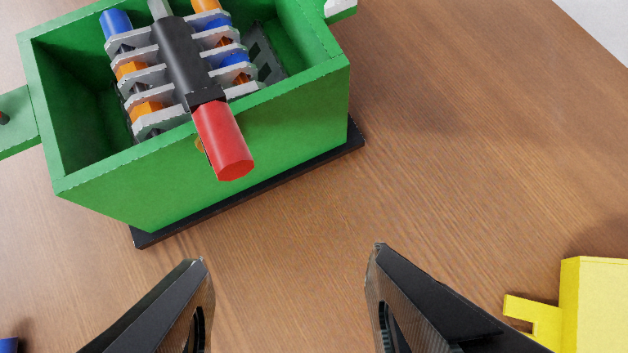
What distance lies between the green toy machine near (145, 182) and the tips of the gripper?
A) 3.8 in
B) 10.0 in
C) 16.1 in
D) 6.2 in
Answer: D) 6.2 in
Which gripper-frame move puts the fingers right at the spot at (222, 337)?
A) left by 2.0 in / down by 6.6 in / forward by 4.5 in
B) left by 2.0 in / up by 6.6 in / forward by 4.5 in
C) right by 2.0 in / up by 6.6 in / forward by 4.5 in
D) right by 2.0 in / down by 6.6 in / forward by 4.5 in
Answer: A) left by 2.0 in / down by 6.6 in / forward by 4.5 in
Depth to the spot at (240, 272), please.
A) 6.5 in
B) 11.3 in
Answer: B) 11.3 in
